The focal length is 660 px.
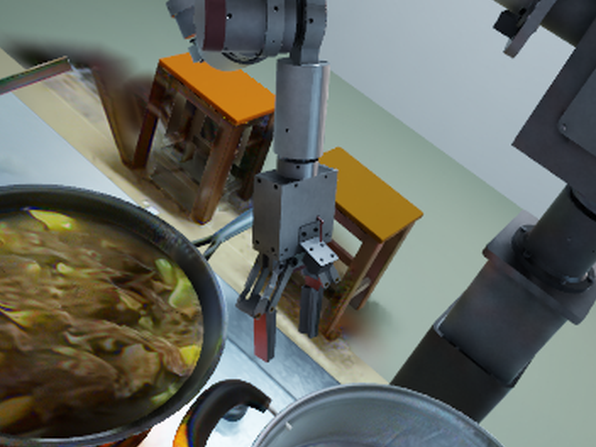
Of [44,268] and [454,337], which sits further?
[454,337]

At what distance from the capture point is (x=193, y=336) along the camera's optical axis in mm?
720

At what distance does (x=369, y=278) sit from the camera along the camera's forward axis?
215.0cm

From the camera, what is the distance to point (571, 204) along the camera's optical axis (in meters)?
0.906

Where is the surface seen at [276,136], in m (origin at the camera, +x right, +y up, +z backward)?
(-0.020, 0.084, -0.644)

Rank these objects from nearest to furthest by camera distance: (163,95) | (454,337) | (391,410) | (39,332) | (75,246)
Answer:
(391,410) → (39,332) → (75,246) → (454,337) → (163,95)

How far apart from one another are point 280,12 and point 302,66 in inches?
2.15

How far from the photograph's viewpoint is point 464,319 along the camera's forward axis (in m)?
1.039

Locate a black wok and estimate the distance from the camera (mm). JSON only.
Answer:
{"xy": [39, 198], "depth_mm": 781}

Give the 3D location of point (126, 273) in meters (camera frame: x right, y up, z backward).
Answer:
(-0.193, -0.056, -0.750)

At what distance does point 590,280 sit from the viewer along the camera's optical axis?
3.161 ft

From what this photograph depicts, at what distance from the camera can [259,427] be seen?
2.708ft

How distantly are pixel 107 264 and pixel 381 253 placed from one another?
1.417m

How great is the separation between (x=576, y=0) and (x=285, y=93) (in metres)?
0.427

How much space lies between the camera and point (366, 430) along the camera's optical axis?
2.084 feet

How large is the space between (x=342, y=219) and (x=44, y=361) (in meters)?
1.345

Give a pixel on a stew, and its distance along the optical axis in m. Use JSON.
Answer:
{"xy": [141, 312], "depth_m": 0.714}

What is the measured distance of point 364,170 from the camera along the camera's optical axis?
2.065 metres
